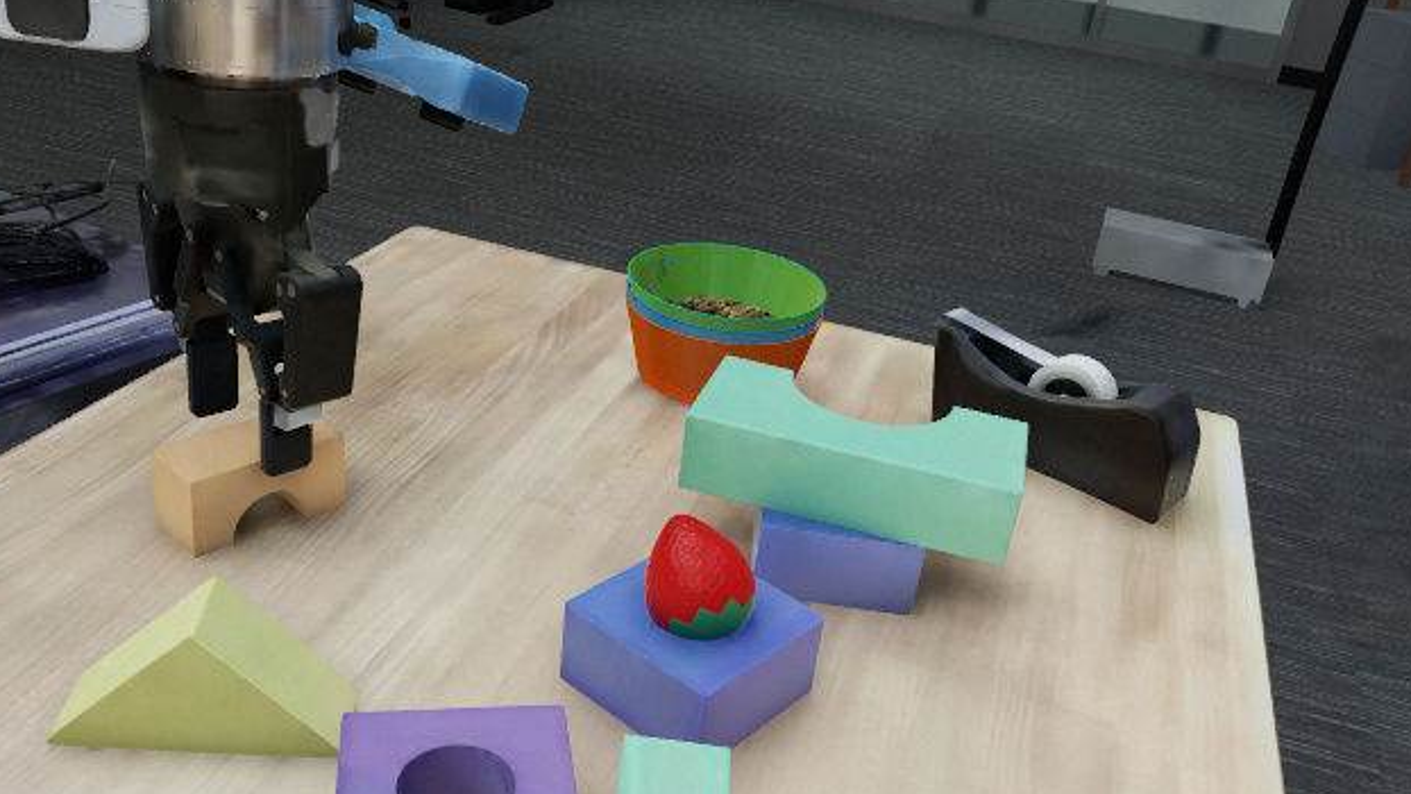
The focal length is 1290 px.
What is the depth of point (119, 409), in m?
0.673
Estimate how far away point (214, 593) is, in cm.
46.5
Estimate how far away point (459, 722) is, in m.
0.439
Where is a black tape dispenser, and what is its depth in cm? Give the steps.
Position in the image: (1001, 375)
Opposite edges: (932, 367), (1192, 467)
Apparent span = sqrt((1192 - 932)**2 + (467 - 367)**2) = 279 px
Real span ~ 15.2 cm
Distance = focal length * real span / apparent span = 1290 * 15.2 / 279 = 70.3 cm
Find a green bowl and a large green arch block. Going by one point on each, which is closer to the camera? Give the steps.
Green bowl: at (774, 284), depth ~ 81.3 cm
Large green arch block: at (747, 452), depth ~ 57.8 cm
Depths: 57.8 < 81.3
Answer: large green arch block
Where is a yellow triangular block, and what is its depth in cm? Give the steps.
Position in the image: (189, 656)
Opposite edges: (199, 752), (209, 578)
Apparent span = sqrt((209 - 199)**2 + (752 - 578)**2) = 174 px
Real span ~ 6.2 cm
Distance = focal length * real span / apparent span = 1290 * 6.2 / 174 = 46.0 cm
